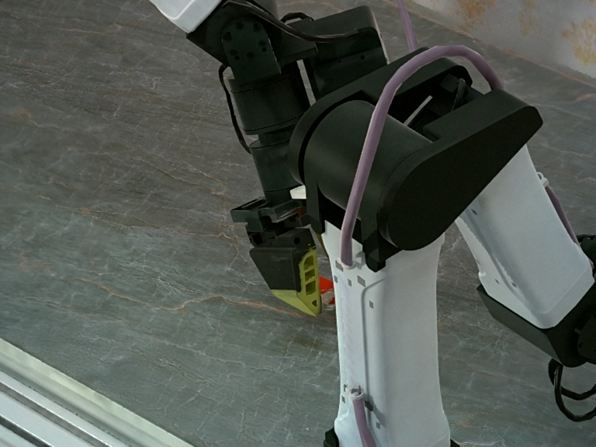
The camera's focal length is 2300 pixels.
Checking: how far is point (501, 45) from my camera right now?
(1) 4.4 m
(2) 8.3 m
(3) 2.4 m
3
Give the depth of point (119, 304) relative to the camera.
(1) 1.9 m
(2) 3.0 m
1
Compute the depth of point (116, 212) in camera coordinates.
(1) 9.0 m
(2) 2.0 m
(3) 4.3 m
2
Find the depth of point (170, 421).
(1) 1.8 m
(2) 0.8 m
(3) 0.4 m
1
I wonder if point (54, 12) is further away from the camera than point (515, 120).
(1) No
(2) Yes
2
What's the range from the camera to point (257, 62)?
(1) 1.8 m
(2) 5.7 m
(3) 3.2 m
1
